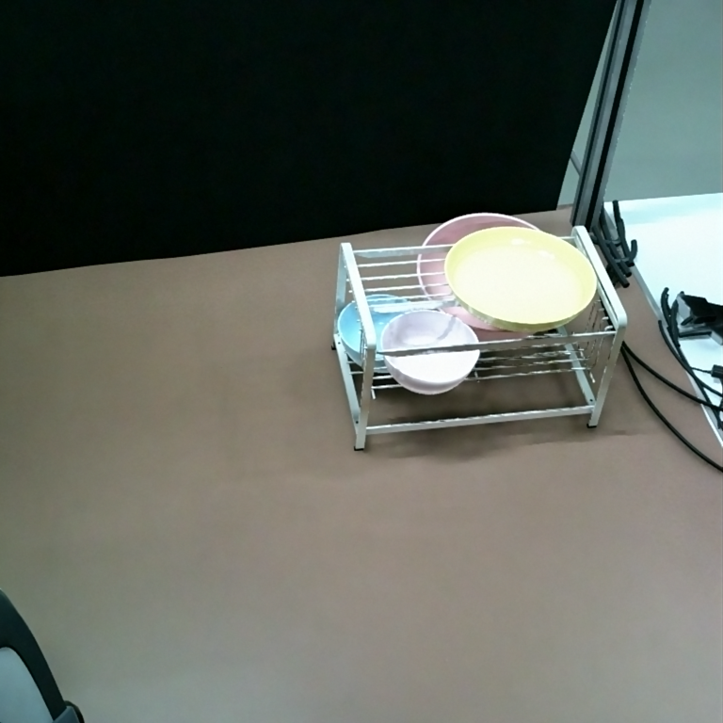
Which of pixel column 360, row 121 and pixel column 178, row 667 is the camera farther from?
pixel column 360, row 121

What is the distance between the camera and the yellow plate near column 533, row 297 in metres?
1.40

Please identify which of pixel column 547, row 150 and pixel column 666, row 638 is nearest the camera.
pixel column 666, row 638

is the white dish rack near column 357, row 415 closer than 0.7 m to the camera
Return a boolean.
false

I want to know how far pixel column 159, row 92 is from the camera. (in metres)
1.49

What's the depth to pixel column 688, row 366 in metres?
1.57

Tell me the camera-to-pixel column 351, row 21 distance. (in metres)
1.48

